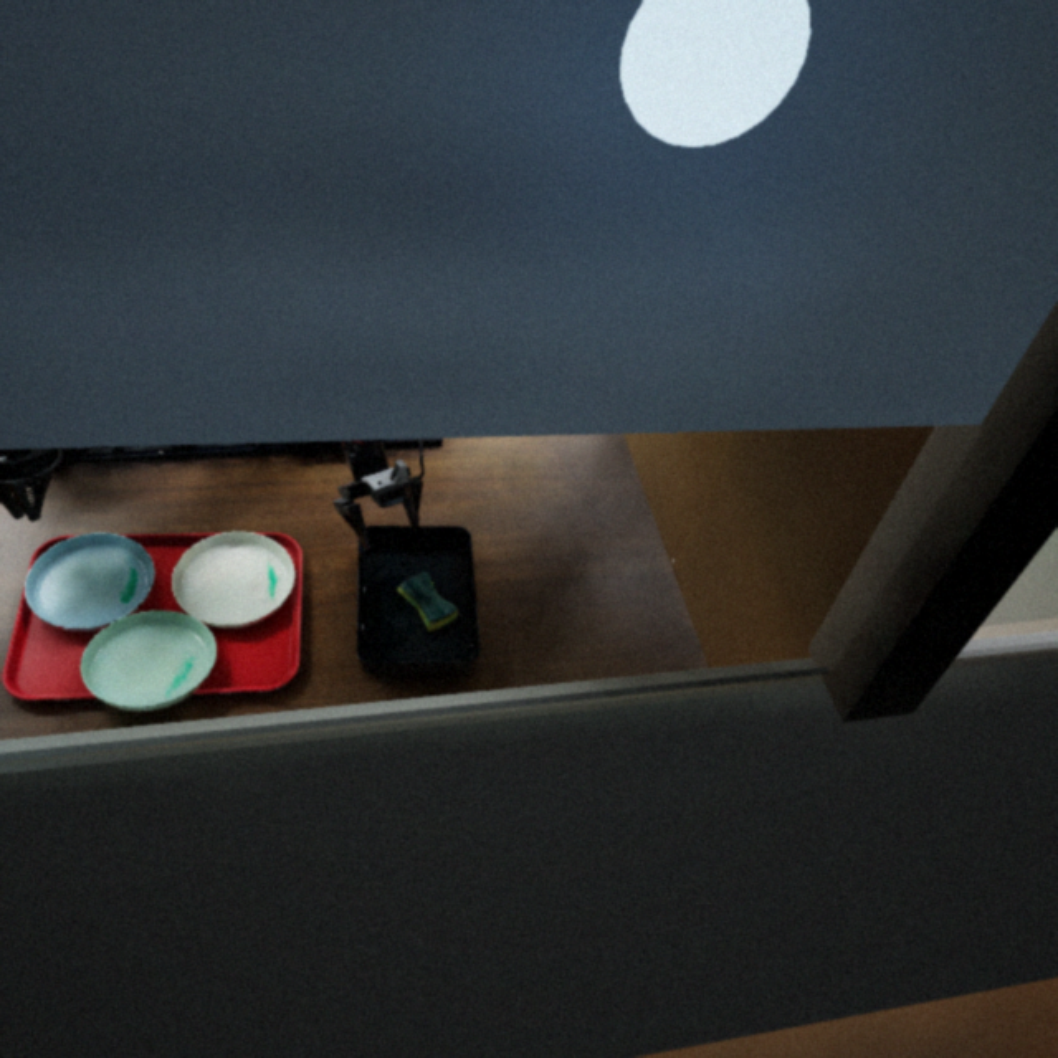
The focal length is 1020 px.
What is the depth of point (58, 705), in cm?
143.3
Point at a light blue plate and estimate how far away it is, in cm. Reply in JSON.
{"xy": [109, 567], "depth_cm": 158.9}
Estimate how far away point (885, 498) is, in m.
1.087
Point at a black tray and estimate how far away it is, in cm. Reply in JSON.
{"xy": [407, 650], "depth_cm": 155.0}
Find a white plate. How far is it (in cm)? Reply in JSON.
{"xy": [214, 577], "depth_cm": 160.0}
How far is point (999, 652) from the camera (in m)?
1.202
